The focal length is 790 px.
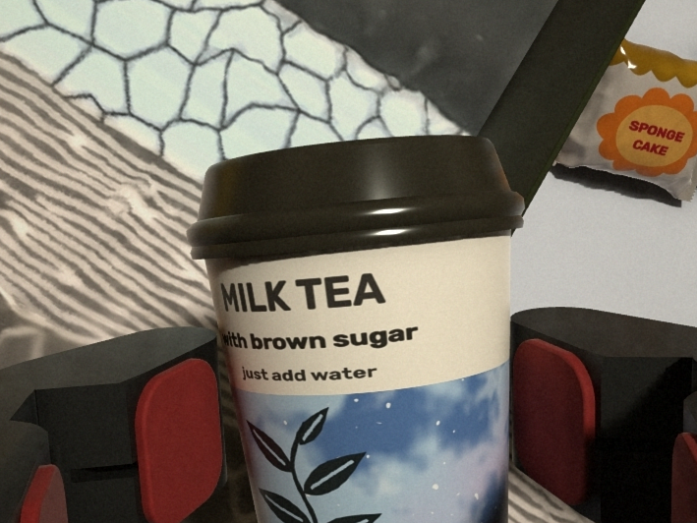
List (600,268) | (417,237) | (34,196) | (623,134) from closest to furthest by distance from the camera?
(417,237), (34,196), (623,134), (600,268)

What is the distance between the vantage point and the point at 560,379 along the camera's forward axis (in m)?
0.174

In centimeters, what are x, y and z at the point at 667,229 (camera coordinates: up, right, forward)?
(1.7, 16.6, 41.6)

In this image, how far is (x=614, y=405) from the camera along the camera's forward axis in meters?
0.164

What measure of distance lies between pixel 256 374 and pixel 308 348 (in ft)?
0.054

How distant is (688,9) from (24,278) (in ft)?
1.204

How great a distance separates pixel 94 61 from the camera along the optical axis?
0.357 metres

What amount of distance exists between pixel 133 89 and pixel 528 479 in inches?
10.29

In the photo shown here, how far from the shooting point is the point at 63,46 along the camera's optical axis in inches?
13.95

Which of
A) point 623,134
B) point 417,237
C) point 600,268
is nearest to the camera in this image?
point 417,237

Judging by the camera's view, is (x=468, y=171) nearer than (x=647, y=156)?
Yes

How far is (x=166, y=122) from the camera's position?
362 mm

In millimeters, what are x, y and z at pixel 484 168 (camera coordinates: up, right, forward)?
(21, 30, 177)

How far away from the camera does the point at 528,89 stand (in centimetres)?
35.7

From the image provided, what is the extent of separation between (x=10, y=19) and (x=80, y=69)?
0.120 feet

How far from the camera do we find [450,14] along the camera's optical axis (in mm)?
403

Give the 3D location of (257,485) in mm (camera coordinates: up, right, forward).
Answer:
(-53, -22, 187)

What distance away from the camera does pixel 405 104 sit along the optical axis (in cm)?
39.1

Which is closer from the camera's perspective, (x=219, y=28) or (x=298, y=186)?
(x=298, y=186)

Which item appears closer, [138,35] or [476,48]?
[138,35]

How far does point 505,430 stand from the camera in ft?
0.620

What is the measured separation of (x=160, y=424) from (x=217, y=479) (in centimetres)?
3.0

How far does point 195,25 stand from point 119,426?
0.254 m
